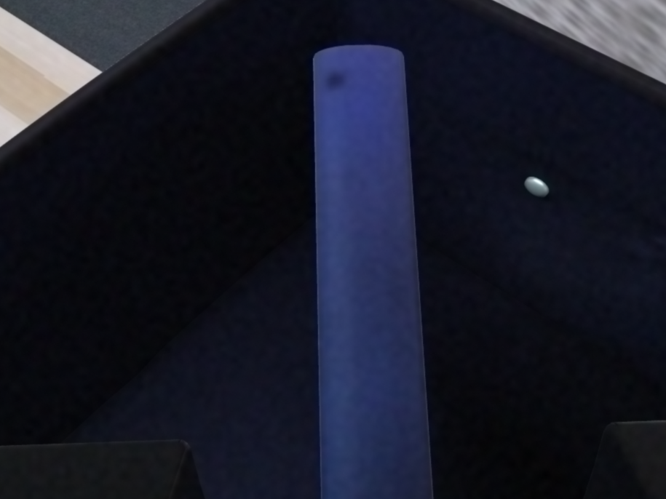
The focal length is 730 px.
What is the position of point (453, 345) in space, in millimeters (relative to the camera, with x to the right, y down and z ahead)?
(62, 49, 377)

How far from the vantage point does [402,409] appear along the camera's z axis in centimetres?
12.9

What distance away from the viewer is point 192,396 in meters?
0.37

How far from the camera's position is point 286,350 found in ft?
1.25

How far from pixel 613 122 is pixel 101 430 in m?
0.28

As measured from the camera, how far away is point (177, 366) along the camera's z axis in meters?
0.38

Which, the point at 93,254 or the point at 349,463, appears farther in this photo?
the point at 93,254

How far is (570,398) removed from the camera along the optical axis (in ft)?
1.19

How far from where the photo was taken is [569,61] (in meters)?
0.23

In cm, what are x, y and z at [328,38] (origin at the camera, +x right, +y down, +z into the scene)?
(-0.2, -8.6, 29.4)

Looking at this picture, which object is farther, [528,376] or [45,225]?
[528,376]

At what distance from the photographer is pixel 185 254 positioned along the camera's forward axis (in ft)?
1.11

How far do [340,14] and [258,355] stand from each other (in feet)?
0.59

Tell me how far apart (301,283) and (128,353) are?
96 mm

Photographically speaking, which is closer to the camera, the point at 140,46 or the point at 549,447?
the point at 140,46

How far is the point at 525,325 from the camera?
379 mm

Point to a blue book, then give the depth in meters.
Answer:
(351, 186), 0.141 meters
